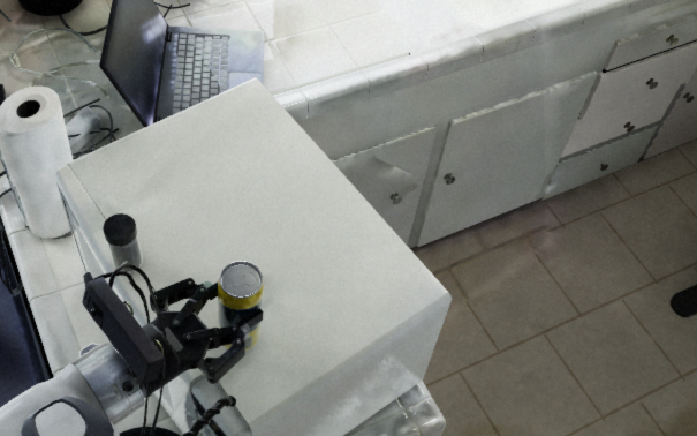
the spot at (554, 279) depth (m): 2.77
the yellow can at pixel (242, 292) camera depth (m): 1.05
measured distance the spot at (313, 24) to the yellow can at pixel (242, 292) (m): 1.11
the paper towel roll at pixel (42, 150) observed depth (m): 1.43
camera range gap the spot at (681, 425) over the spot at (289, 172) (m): 1.16
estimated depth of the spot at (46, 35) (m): 1.91
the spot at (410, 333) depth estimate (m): 1.25
